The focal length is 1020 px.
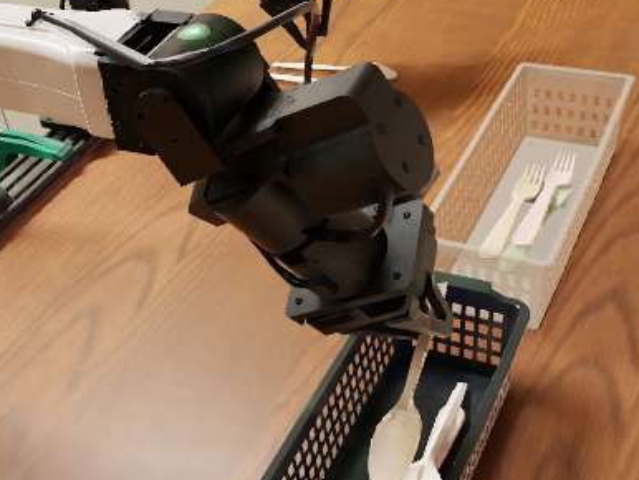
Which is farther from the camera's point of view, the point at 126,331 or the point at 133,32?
the point at 126,331

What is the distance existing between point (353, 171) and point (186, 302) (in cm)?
50.3

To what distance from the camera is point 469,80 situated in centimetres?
129.4

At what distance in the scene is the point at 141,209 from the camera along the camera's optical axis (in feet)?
3.723

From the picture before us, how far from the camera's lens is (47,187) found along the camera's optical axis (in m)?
1.172

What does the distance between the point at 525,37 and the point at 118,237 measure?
0.623 metres

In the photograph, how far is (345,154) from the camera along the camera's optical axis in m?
0.529

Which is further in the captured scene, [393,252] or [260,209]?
[393,252]

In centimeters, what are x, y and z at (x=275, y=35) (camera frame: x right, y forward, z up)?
(-6.1, 144.2, 28.5)

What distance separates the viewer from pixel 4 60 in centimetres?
58.3

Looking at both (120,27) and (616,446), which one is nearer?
(120,27)

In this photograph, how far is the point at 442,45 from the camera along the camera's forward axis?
1.374m

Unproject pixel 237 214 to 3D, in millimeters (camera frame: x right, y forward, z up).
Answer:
(-46, 572, 14)

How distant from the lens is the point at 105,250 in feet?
3.544

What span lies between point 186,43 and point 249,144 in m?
0.064

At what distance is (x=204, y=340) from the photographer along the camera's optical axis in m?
0.954

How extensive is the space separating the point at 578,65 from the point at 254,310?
580 millimetres
